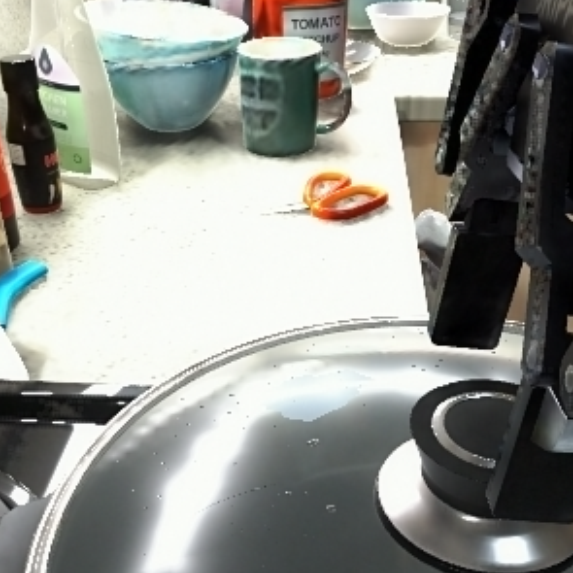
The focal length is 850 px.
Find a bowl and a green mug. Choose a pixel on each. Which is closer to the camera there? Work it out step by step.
Bowl: at (173, 26), depth: about 105.2 cm
Green mug: at (276, 133), depth: about 90.7 cm
Comparison: 90.7 < 105.2
Closer to the camera: green mug
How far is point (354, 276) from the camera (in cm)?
68.4
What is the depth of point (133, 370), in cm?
57.6
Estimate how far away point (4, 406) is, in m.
0.444
